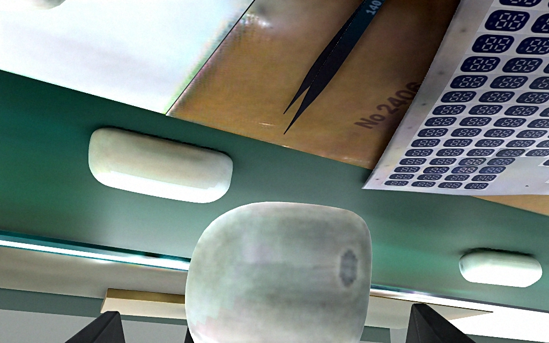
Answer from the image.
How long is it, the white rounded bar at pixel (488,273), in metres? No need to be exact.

Around 0.10 m.

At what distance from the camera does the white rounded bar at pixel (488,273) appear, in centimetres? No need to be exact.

Around 60 cm.

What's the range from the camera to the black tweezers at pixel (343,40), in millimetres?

Around 253 mm.

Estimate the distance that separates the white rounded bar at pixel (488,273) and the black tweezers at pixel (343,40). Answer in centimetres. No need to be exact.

Around 45 cm.

